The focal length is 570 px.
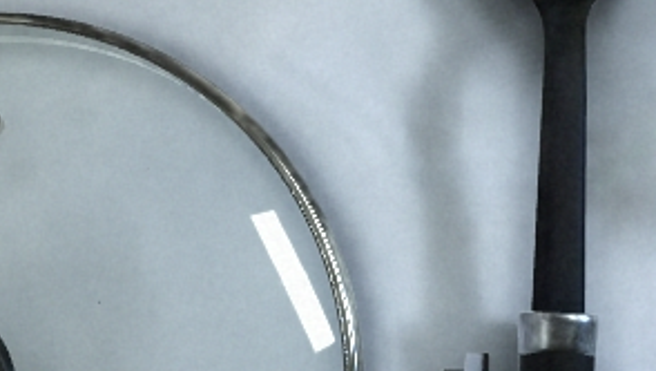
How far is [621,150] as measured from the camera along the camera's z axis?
0.186 meters

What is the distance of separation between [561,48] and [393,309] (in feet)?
0.326

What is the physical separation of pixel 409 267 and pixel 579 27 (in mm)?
93

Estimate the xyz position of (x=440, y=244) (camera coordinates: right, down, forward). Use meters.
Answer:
(0.039, 0.020, 0.194)

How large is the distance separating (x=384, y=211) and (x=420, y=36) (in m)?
0.064

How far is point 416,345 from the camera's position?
18.9cm

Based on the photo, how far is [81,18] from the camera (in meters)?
0.241

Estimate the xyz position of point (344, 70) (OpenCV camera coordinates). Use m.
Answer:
(0.008, -0.040, 0.215)

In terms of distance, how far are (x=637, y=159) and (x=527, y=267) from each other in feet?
0.177

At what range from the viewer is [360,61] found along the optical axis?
214 mm

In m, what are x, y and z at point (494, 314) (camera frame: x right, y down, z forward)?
(0.056, 0.043, 0.185)

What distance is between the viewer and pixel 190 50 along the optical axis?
229 millimetres

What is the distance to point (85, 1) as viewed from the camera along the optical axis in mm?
242

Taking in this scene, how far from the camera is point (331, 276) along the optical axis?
18.7 cm

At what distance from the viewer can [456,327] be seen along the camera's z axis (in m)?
0.187

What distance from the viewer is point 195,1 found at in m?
0.233
